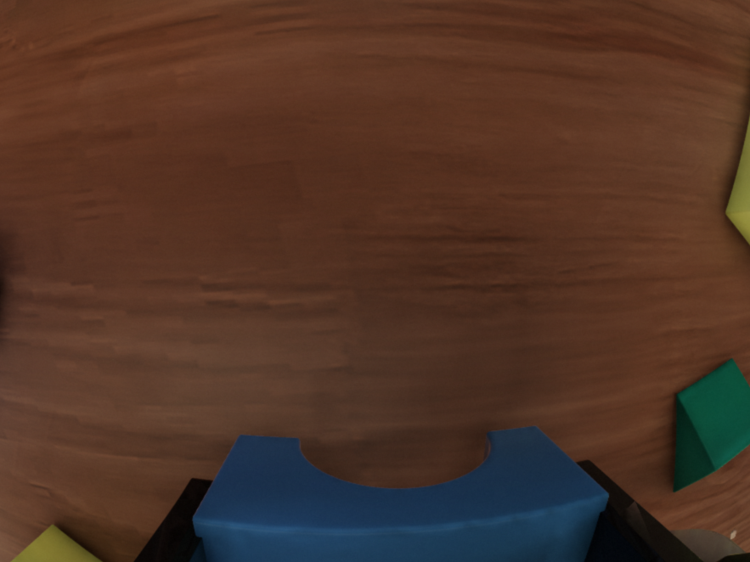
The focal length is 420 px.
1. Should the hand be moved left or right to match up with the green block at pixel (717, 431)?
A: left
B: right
B
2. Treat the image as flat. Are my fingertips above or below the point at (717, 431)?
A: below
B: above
A
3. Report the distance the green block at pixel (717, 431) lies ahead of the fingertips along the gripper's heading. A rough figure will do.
1 centimetre
